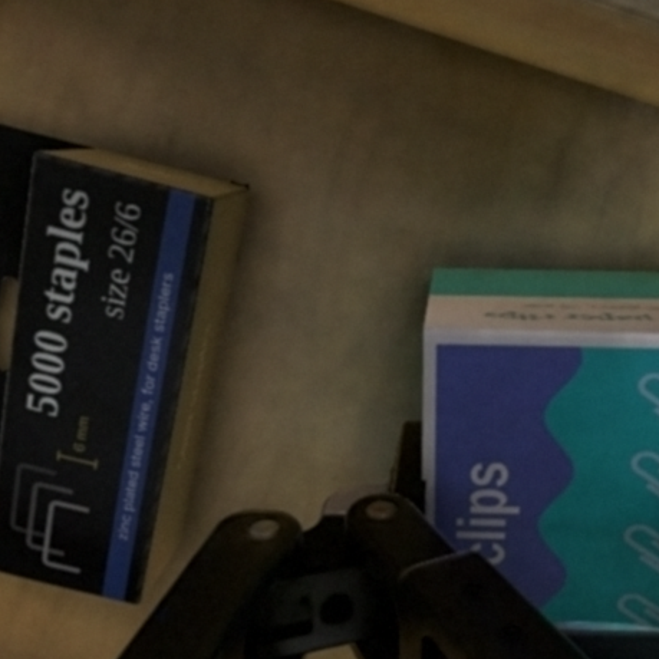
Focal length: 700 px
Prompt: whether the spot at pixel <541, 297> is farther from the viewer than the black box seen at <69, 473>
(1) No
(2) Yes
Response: (1) No

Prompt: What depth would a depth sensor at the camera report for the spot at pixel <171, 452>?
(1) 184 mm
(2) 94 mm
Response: (1) 184 mm

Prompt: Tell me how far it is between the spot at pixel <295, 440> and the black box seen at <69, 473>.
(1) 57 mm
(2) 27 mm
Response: (1) 57 mm

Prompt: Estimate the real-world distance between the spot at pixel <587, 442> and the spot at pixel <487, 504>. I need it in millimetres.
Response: 22 mm

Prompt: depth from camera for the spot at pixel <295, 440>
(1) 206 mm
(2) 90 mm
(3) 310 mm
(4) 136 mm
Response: (1) 206 mm

